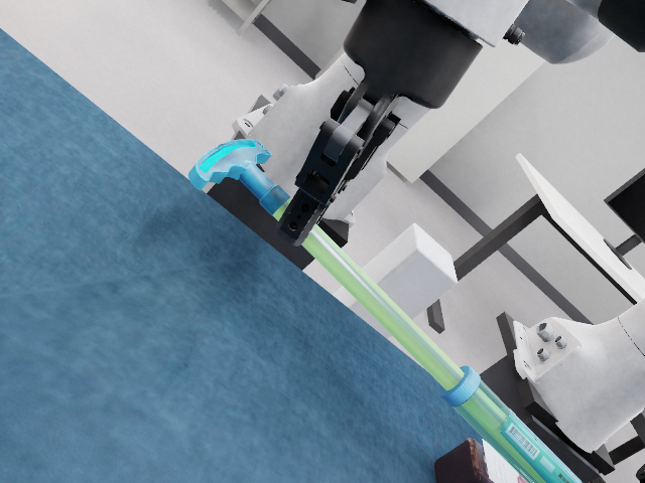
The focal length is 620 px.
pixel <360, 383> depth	21.4in
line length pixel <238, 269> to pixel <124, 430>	8.3in
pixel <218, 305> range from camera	18.6in
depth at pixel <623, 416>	31.3in
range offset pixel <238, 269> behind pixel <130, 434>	7.5in
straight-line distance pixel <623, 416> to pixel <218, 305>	23.5in
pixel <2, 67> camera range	18.9in
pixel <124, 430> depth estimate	13.2in
